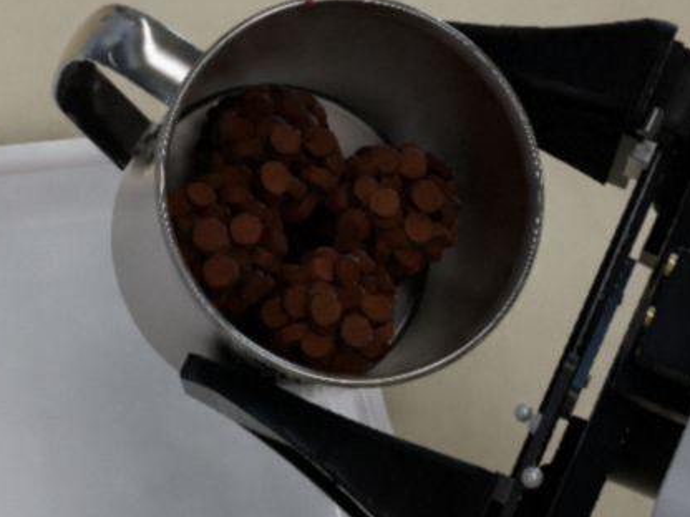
1. Please compute the straight-line distance between pixel column 208, row 73 and pixel column 17, row 45.
1. 16 cm
2. 10 cm
1
2. Please compute the straight-line distance between pixel column 317, row 347 and pixel column 677, row 130.
1. 5 cm
2. 9 cm
2
3. Please compute the straight-line distance between pixel column 254, row 352 and pixel column 254, row 289.
1. 2 cm
2. 4 cm
2
